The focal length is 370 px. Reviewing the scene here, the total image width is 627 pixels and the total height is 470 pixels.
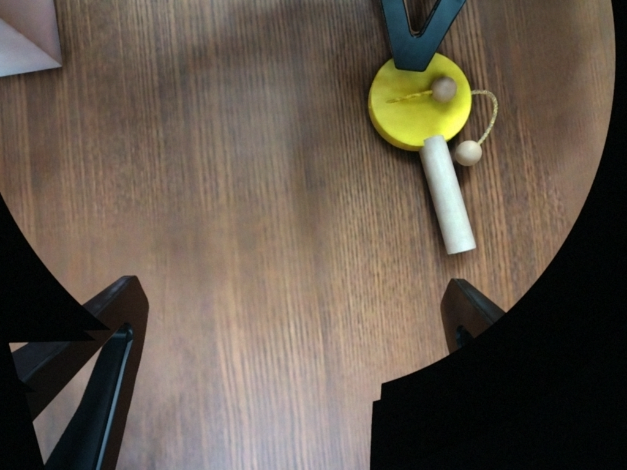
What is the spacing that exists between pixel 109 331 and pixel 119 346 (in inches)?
0.47

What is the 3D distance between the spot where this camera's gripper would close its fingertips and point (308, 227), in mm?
77

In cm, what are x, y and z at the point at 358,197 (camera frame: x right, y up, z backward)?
(2.3, 1.9, -19.0)

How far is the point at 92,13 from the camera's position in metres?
0.187

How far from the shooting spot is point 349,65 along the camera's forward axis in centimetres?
19.2

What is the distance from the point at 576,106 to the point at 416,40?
9.9 cm

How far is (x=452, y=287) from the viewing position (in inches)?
4.28

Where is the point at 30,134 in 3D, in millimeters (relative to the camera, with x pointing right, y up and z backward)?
(-139, 49, -183)

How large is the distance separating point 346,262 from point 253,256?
47mm

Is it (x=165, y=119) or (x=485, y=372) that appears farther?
(x=165, y=119)

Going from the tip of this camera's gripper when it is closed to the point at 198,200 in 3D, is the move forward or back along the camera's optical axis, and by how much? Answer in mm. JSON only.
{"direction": "forward", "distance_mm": 72}

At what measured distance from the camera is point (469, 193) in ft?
0.632

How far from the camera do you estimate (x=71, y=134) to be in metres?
0.184

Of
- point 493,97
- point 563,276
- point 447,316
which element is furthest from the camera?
point 493,97

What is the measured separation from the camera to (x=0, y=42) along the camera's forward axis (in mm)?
159

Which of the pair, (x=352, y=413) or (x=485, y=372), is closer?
(x=485, y=372)

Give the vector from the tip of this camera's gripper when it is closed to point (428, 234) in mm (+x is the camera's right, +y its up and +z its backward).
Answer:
(65, 17, -77)

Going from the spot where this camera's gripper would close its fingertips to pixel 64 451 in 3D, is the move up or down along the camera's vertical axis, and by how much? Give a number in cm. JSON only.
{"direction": "down", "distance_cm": 3.7}

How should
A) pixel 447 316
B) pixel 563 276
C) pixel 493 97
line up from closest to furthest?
pixel 563 276 < pixel 447 316 < pixel 493 97

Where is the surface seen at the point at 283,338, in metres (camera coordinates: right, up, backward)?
(-0.015, -0.052, -0.186)

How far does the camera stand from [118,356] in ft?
0.336

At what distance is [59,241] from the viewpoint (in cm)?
18.2

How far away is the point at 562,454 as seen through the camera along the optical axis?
1.5 cm

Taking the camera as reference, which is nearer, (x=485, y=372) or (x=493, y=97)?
(x=485, y=372)

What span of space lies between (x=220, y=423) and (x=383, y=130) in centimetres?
16.5

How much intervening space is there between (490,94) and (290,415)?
185mm

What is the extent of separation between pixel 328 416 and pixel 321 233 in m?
0.091
